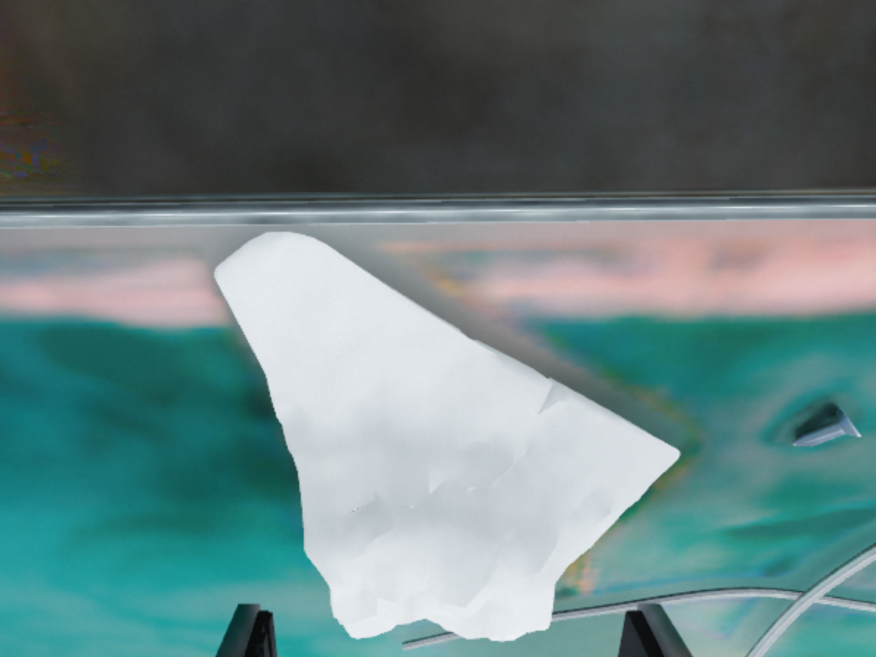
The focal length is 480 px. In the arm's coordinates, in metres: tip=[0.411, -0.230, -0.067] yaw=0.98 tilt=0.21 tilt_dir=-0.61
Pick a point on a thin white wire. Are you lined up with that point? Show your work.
Thin white wire: pixel (741, 590)
Going straight down, the gripper lands at: (440, 534)
Offset right in the image ≈ 0.086 m
Offset up in the image ≈ -0.024 m
Image right, in the arm's axes = (cos(yaw), sin(yaw)) = (cos(0.98), sin(0.98)) = (0.557, 0.830)
Image up, in the arm's axes = (-sin(yaw), cos(yaw)) = (-0.830, 0.557)
Move = offset right × image right + offset up × image up = 0.086 × (0.557, 0.830) + (-0.024) × (-0.830, 0.557) = (0.068, 0.058) m
New position = tip + move = (0.411, -0.230) + (0.068, 0.058) = (0.479, -0.172) m
Distance to move = √(0.068² + 0.058²) = 0.089 m
Lined up (within 0.02 m)? 0.089 ≥ 0.02, so no
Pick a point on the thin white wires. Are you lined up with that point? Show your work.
Thin white wires: pixel (807, 597)
Going straight down, the gripper lands at: (440, 534)
Offset right in the image ≈ 0.102 m
Offset up in the image ≈ -0.022 m
Image right, in the arm's axes = (cos(yaw), sin(yaw)) = (cos(0.98), sin(0.98)) = (0.557, 0.830)
Image up, in the arm's axes = (-sin(yaw), cos(yaw)) = (-0.830, 0.557)
Move = offset right × image right + offset up × image up = 0.102 × (0.557, 0.830) + (-0.022) × (-0.830, 0.557) = (0.075, 0.072) m
New position = tip + move = (0.411, -0.230) + (0.075, 0.072) = (0.486, -0.158) m
Distance to move = √(0.075² + 0.072²) = 0.104 m
Lined up (within 0.02 m)? 0.104 ≥ 0.02, so no
